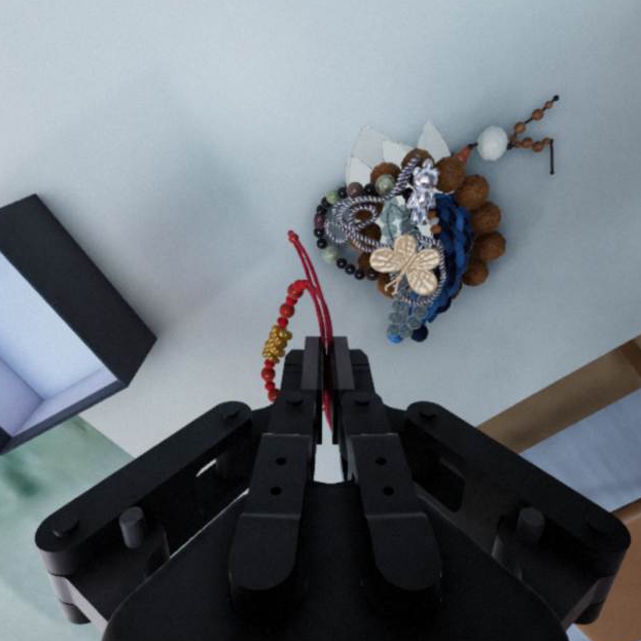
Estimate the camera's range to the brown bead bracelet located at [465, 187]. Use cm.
27.0 cm or so.
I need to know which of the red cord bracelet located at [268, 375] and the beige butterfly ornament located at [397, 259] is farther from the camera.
Farther: the beige butterfly ornament
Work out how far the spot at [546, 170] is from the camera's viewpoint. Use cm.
Estimated at 28.0 cm.
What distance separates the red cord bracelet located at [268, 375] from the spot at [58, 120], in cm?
About 19.7 cm.
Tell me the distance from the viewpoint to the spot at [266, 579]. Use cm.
I'd say 8.3 cm.
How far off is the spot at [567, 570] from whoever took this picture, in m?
The camera is 0.101 m from the spot at [567, 570].
